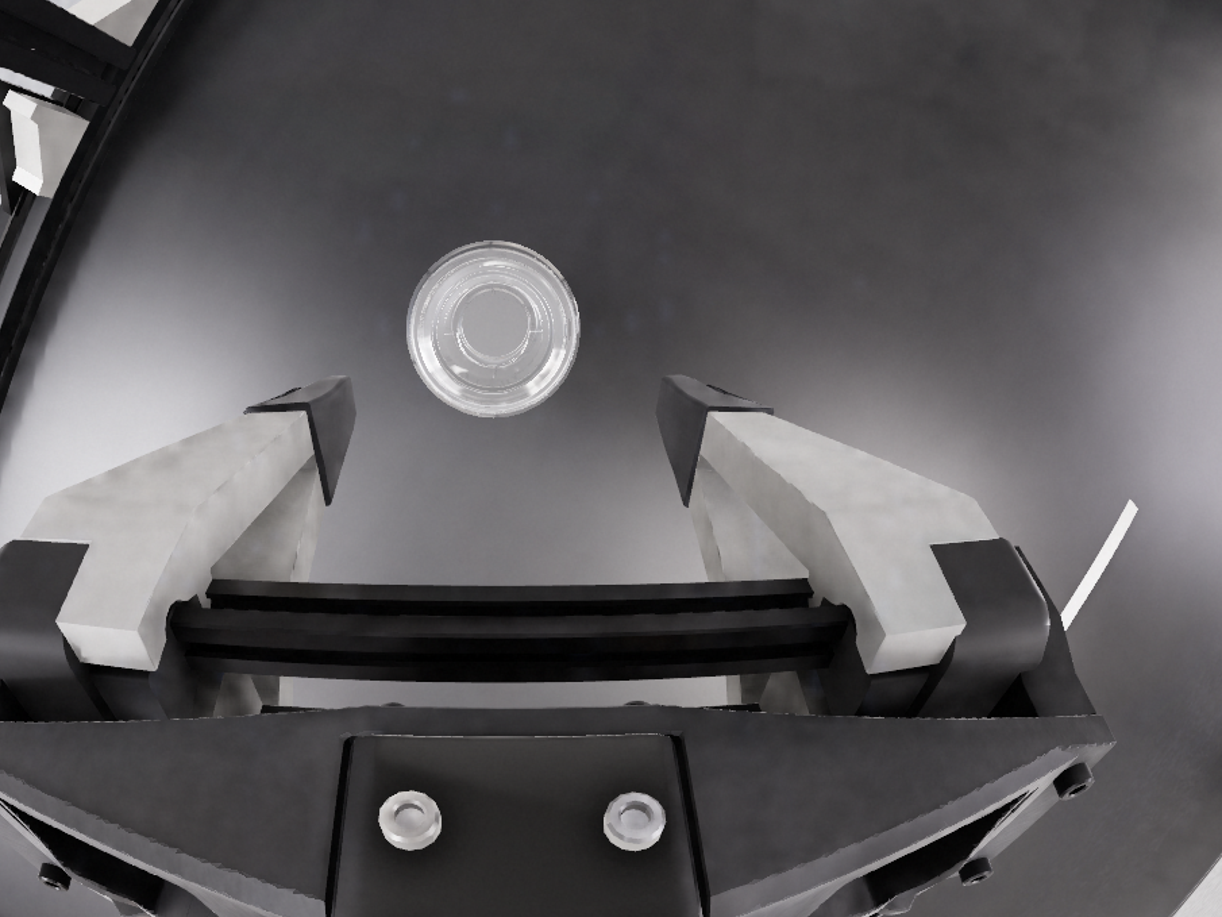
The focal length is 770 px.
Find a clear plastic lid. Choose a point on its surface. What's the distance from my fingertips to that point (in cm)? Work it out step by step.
Where the fingertips would meet: pixel (506, 414), depth ≈ 16.7 cm
Clear plastic lid: pixel (477, 354), depth ≈ 20.2 cm
Forward = object depth − fingertip depth = 20.2 − 16.7 = 3.5 cm
Right of the fingertips ≈ -0.9 cm
Down from the fingertips ≈ -1.7 cm
Total distance = √(forward² + right² + down²) = √(3.5² + (-0.9)² + (-1.7)²) = 4.0 cm
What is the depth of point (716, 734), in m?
0.06
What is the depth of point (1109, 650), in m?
0.28
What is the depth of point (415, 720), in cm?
6.2
